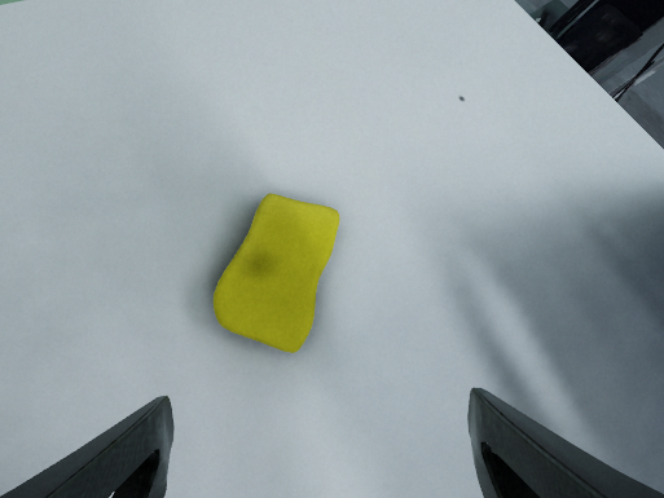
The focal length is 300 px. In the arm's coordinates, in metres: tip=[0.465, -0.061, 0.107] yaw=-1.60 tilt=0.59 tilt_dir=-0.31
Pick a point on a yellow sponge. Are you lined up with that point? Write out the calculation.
Yellow sponge: at (276, 283)
Going straight down, the gripper lands at: (285, 364)
Error right in the image ≈ -0.008 m
Error up in the image ≈ 0.048 m
Image right, in the arm's axes = (cos(yaw), sin(yaw)) = (cos(-1.60), sin(-1.60)) = (-0.029, -1.000)
Image up, in the arm's axes = (-sin(yaw), cos(yaw)) = (1.000, -0.029)
Move = error right × image right + error up × image up = -0.008 × (-0.029, -1.000) + 0.048 × (1.000, -0.029) = (0.048, 0.007) m
Goal = tip + move = (0.465, -0.061) + (0.048, 0.007) = (0.513, -0.054) m
Length of the move = √(0.048² + 0.007²) = 0.049 m
Lined up (within 0.02 m)? 0.049 ≥ 0.02, so no
